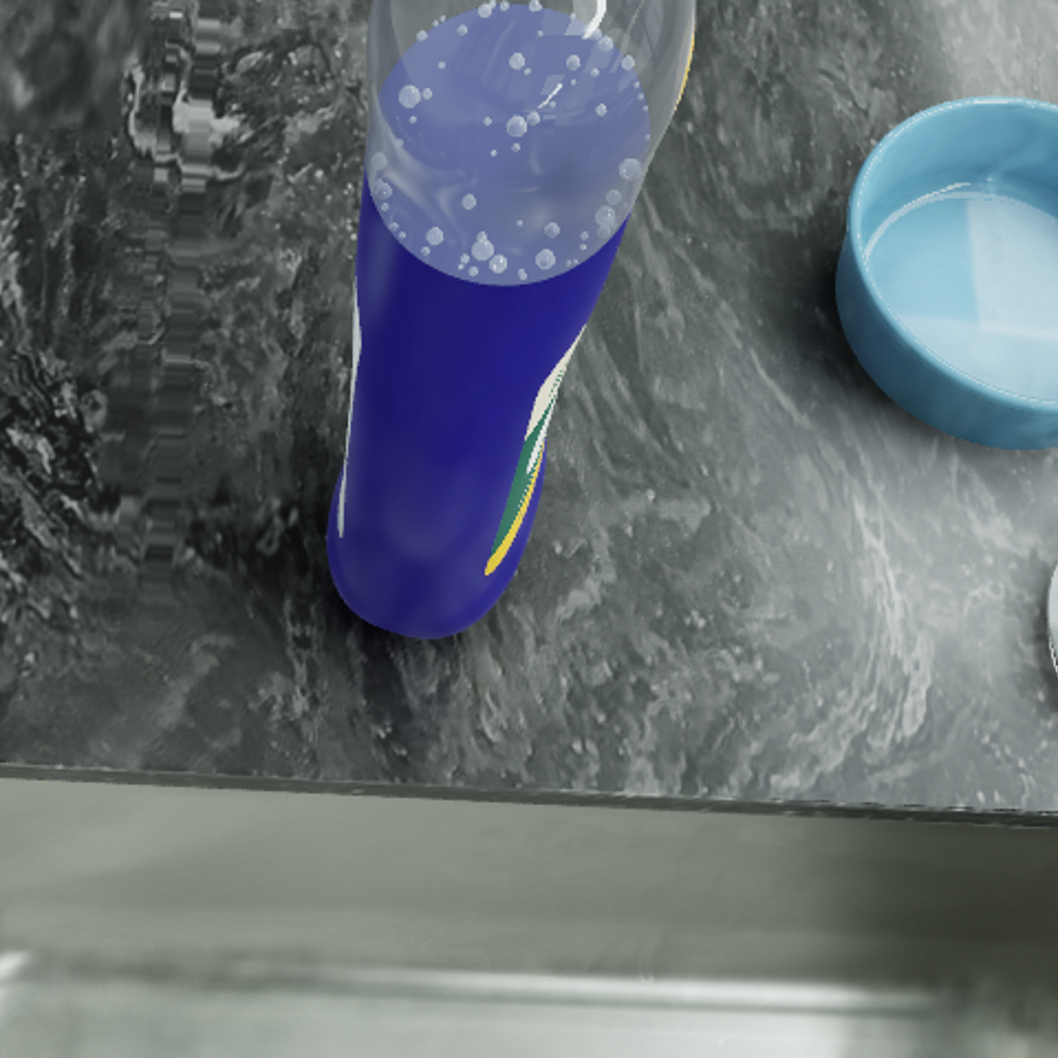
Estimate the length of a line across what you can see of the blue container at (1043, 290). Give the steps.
Real size ≈ 11.5 cm
Opposite edges: (1043, 101), (1043, 449)
Apparent size = 449 - 101 = 348 px
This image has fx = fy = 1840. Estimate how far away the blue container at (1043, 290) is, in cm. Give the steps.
Depth = focal length × real size / apparent size = 1840 × 11.5 / 348 = 60.8 cm
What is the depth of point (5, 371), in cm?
55.8
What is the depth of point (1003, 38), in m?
0.647
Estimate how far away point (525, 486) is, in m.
0.476
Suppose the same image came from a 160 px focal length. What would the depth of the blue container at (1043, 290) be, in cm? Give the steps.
Depth = focal length × real size / apparent size = 160 × 11.5 / 348 = 5.3 cm
